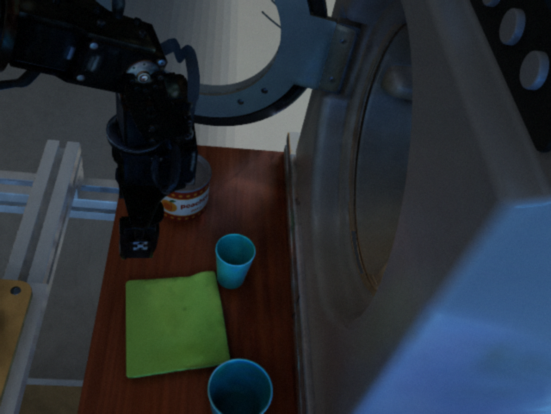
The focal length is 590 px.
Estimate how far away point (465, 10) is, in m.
0.33
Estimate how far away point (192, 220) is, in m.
0.70
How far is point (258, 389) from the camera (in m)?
0.56
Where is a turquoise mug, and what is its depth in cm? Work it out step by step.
Position in the image: (250, 393)
Opposite edges: (207, 386), (272, 386)
Span in the image = 272 − 207 = 65 px
Actual span ≈ 5.8 cm
Depth = focal length × actual span / span in the image = 590 × 5.8 / 65 = 52.6 cm
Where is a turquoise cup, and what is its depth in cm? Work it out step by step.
Position in the image: (233, 250)
Opposite edges: (235, 233), (235, 288)
Span in the image = 288 − 233 = 55 px
Actual span ≈ 6.1 cm
Depth = focal length × actual span / span in the image = 590 × 6.1 / 55 = 65.4 cm
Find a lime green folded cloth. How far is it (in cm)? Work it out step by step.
Position in the image: (170, 323)
Opposite edges: (125, 330), (223, 316)
Span in the image = √((223 − 125)² + (330 − 316)²) = 99 px
Actual span ≈ 9.9 cm
Depth = focal length × actual span / span in the image = 590 × 9.9 / 99 = 59.0 cm
